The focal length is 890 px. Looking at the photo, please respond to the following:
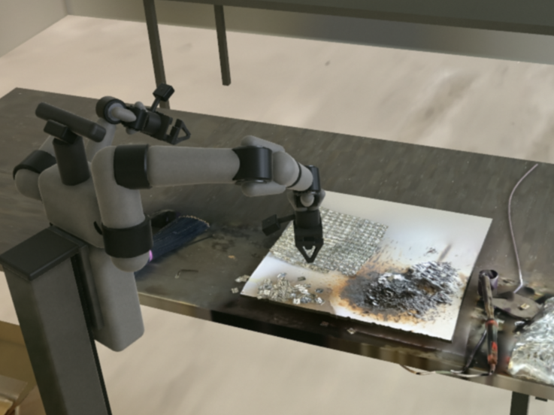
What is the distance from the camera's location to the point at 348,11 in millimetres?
3877

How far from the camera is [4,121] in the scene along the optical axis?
3.08m

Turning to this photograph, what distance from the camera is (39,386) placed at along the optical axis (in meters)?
1.97

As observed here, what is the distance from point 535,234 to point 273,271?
0.69 metres

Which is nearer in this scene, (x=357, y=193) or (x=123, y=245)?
(x=123, y=245)

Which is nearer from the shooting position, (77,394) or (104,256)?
(104,256)

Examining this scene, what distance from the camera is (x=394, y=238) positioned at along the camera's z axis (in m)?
2.29

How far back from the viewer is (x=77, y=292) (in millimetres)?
1847

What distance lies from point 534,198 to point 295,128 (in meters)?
0.82

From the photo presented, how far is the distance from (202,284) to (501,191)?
2.923 feet

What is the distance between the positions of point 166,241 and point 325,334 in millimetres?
534

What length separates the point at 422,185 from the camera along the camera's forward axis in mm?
2548

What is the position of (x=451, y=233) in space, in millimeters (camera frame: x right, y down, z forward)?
(451, 67, 2294)

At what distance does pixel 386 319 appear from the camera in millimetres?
2028

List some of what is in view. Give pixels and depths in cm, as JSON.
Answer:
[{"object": "white stained board", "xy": [397, 291], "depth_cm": 210.8}, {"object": "flat teardrop-shaped plate", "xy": [504, 299], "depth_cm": 209.1}]

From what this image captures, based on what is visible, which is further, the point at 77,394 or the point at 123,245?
the point at 77,394

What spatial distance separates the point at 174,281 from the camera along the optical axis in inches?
88.47

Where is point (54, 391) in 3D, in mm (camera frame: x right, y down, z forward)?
(-482, 398, 1926)
